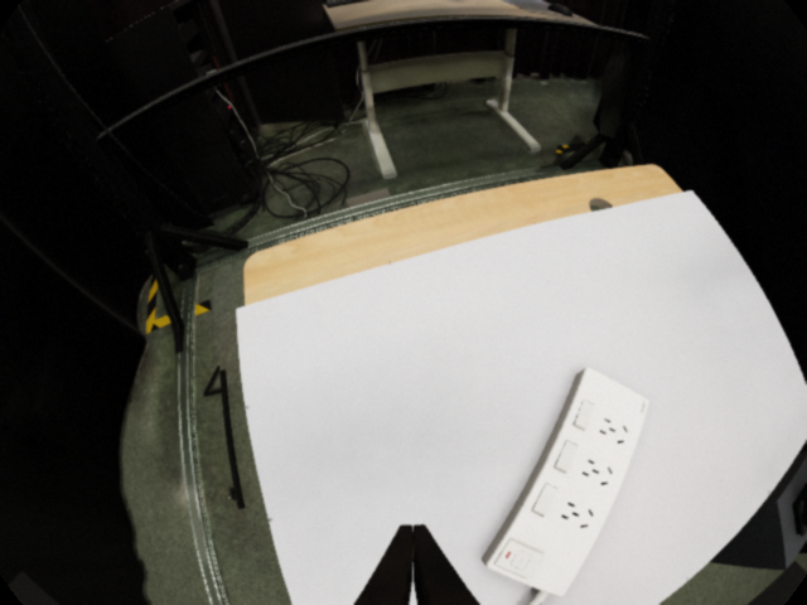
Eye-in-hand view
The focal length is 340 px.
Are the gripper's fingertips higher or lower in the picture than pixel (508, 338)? lower
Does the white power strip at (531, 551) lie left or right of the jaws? right
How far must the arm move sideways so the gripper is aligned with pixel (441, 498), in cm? 3.3 centimeters right
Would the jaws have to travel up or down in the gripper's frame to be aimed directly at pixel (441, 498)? down
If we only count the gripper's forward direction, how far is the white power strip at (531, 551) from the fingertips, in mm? 100 millimeters
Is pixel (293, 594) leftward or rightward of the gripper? left
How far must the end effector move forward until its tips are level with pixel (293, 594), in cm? 9.7 centimeters
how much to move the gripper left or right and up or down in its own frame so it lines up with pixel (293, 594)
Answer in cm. 11.0 centimeters left and 22.2 centimeters down
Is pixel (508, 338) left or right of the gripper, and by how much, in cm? 11.1 centimeters right
